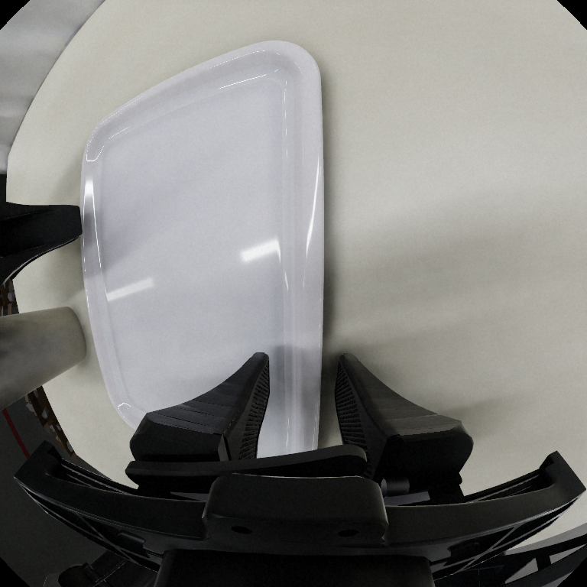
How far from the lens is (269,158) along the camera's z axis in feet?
0.367

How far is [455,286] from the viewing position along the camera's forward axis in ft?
0.319

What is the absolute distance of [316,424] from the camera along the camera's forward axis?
0.120 m

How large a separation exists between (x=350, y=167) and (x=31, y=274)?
43.9cm

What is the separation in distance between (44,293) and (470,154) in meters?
0.432

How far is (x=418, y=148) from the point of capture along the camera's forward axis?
0.091 meters

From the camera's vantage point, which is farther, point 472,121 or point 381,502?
point 472,121

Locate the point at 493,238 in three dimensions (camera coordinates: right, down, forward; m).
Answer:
(0.081, -0.022, 0.087)

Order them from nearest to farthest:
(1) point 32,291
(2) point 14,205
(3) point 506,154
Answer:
(3) point 506,154 → (2) point 14,205 → (1) point 32,291

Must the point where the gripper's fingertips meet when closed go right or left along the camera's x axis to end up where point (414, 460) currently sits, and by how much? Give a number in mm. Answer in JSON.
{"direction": "right", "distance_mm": 22}

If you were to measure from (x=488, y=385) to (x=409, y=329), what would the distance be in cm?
4.9

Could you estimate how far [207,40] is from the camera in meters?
0.111

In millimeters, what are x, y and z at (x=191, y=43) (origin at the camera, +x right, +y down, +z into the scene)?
(-66, -163, 114)

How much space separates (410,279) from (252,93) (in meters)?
0.115

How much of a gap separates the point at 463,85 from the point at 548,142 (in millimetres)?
45

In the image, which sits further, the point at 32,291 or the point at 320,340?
the point at 32,291

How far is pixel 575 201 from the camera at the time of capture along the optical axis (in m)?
0.067

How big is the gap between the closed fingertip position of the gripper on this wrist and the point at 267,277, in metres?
0.045

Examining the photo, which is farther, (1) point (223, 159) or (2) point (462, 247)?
(1) point (223, 159)

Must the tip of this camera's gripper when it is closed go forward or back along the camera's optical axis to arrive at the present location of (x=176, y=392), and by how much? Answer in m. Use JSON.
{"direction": "forward", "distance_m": 0.047}

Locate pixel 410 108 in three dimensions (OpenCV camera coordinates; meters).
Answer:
(0.049, -0.077, 0.088)

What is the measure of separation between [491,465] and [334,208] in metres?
0.161

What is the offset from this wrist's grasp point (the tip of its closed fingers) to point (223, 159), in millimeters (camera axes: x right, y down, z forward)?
(-39, -101, 1)

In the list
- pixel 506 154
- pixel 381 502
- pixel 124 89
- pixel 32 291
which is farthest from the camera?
pixel 32 291

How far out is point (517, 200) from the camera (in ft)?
0.262

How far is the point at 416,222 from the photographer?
3.87 inches

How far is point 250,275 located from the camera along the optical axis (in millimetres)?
127
